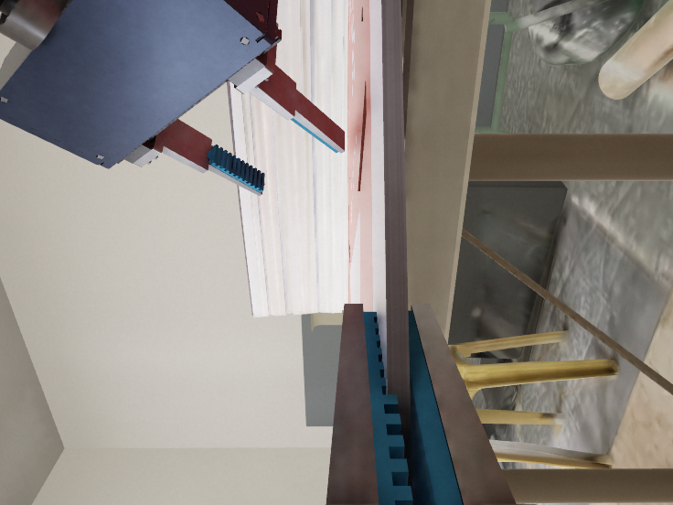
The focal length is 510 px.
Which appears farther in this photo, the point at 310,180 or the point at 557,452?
the point at 557,452

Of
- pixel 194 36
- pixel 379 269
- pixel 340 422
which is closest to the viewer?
pixel 340 422

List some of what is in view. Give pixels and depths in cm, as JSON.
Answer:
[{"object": "beige roll", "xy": [645, 50], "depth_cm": 109.4}, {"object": "yellow stool", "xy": [583, 370], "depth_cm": 138.8}]

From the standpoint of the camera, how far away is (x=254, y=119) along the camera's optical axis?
65.7 centimetres

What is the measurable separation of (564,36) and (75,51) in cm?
133.4

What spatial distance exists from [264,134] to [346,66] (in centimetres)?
13.6

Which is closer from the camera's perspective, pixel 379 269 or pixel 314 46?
pixel 379 269

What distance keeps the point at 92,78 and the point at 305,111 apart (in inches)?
4.65

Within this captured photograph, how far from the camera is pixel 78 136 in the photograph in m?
0.307

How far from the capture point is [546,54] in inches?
53.61

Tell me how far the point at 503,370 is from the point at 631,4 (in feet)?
3.201

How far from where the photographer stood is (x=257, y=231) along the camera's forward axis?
0.734m

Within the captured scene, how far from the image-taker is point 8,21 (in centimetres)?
23.0

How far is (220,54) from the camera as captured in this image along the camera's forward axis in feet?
0.823

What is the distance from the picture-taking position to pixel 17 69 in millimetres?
260

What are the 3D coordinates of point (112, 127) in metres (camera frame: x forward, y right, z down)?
(0.299, -0.132, -0.073)

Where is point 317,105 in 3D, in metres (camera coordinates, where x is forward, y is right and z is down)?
(0.652, -0.024, -0.189)

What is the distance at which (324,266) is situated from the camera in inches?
30.29
